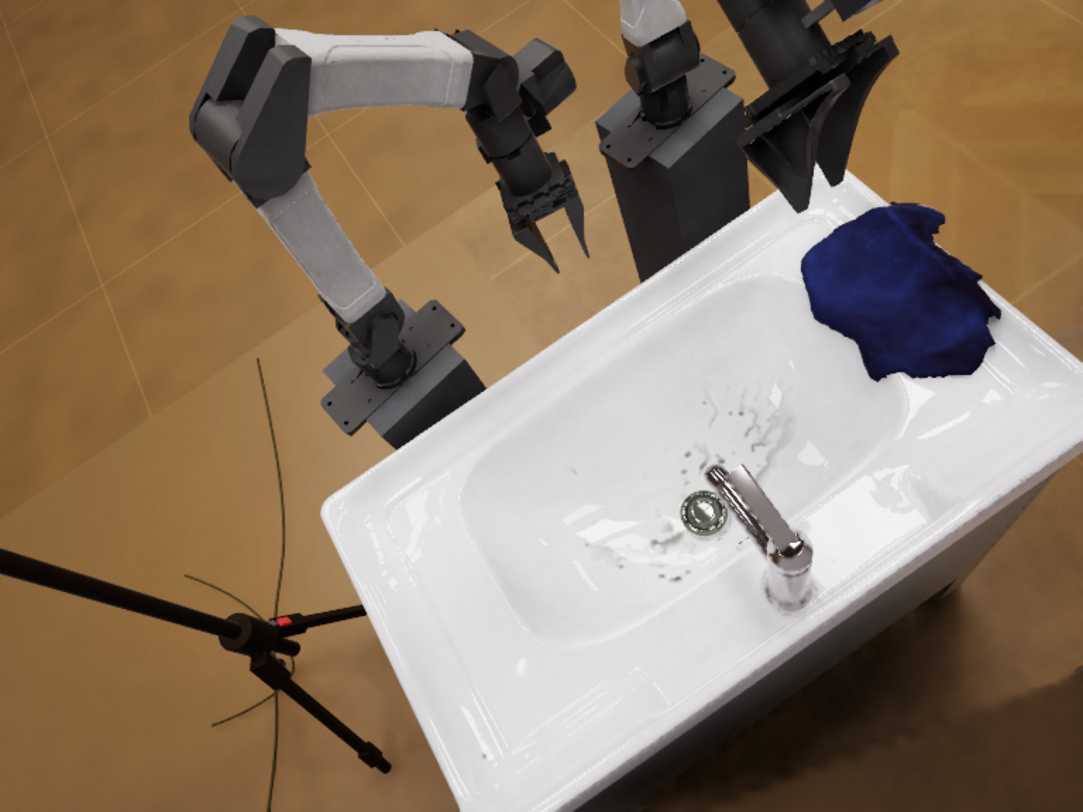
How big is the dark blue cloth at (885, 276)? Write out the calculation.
True size ≈ 21.7 cm
Endpoints: (850, 219), (947, 376)
Size in pixels = √((947 − 850)² + (376 − 219)²) = 185 px
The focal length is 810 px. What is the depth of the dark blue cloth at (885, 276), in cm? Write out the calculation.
Distance = focal length × true size ÷ size in pixels = 810 × 21.7 ÷ 185 = 95.0 cm
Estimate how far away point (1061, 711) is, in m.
1.334
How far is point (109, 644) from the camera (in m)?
1.858
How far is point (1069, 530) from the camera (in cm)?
144.4
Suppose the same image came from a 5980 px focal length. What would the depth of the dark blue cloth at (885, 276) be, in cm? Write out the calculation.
Distance = focal length × true size ÷ size in pixels = 5980 × 21.7 ÷ 185 = 701.4 cm
